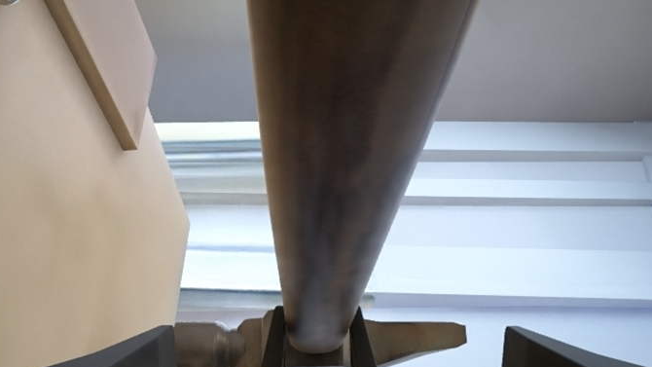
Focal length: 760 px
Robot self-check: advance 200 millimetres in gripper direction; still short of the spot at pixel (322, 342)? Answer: no
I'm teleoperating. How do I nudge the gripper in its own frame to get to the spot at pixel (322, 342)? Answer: 2 millimetres to the left, 59 millimetres down, 102 millimetres forward
